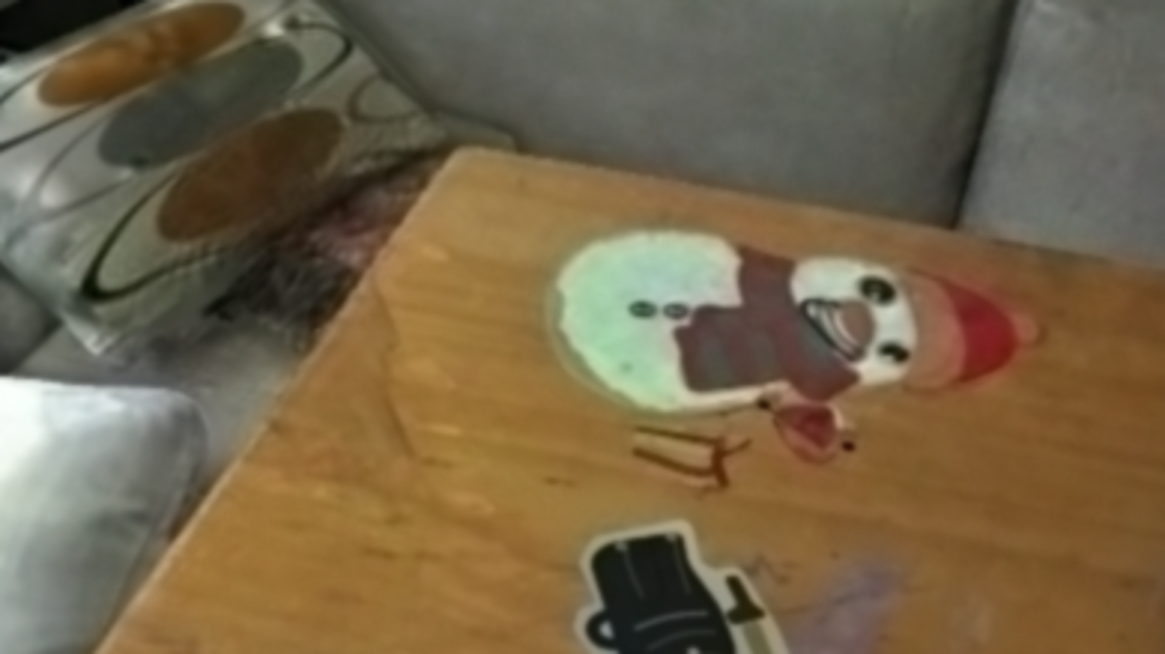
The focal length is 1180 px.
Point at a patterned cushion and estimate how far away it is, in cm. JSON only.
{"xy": [207, 174], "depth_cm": 114.4}
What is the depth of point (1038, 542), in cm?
30.9
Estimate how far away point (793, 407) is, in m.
0.343
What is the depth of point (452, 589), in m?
0.293
